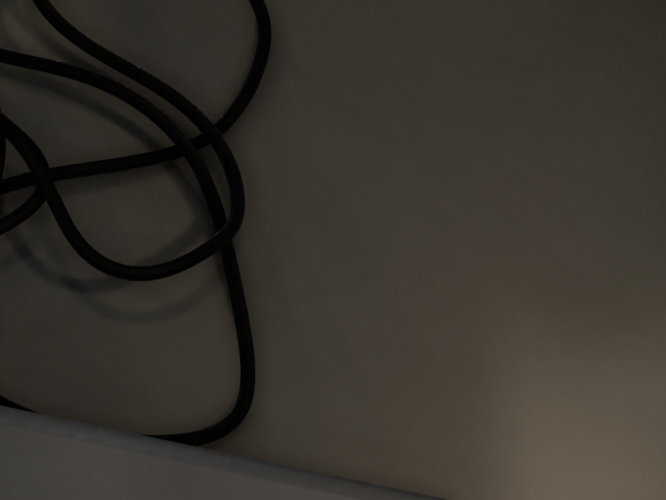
Question: Find the depth of the surface at <200, 130>. [millimetres]
Answer: 562

Question: How far is the surface at <14, 63> located from the surface at <211, 497>? [millimetres]
Answer: 113

Question: distance camera the surface at <132, 482>
[millimetres]
Answer: 494

Question: What is the depth value of the surface at <196, 442>? [millimetres]
Answer: 523

Question: what depth is the surface at <211, 497> at
[millimetres]
Answer: 497

